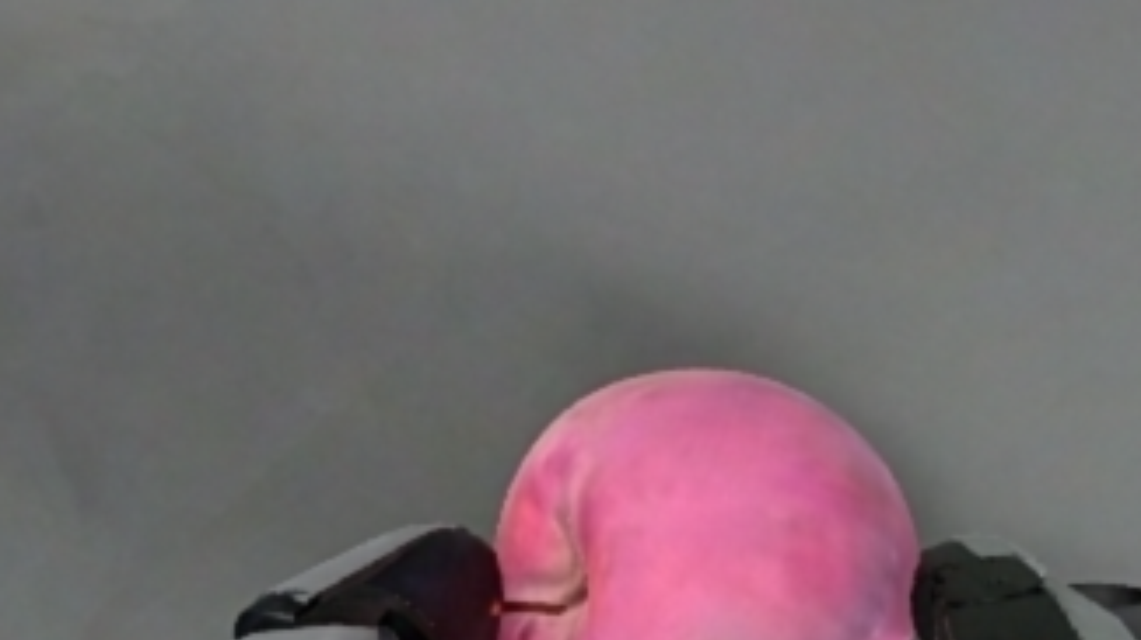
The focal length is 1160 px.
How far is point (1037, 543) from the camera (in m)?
0.270
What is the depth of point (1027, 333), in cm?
25.5
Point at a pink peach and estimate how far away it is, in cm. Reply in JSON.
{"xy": [663, 501], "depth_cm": 17.7}
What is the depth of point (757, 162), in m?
0.244
